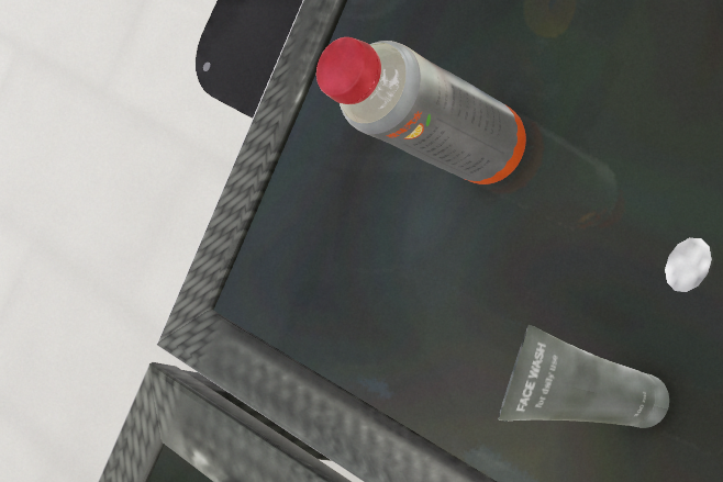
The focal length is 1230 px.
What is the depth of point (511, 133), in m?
0.834
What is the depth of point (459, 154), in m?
0.805
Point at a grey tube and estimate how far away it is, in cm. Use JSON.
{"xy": [560, 385], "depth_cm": 66.8}
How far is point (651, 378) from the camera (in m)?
0.751
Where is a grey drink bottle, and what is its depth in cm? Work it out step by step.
Pixel: (415, 107)
Endpoints: (417, 157), (457, 77)
Apparent size = √((457 - 417)² + (157 - 77)²) = 89 px
Real size ≈ 5.8 cm
Distance from the camera = focal length × real size / apparent size = 1230 × 5.8 / 89 = 80.2 cm
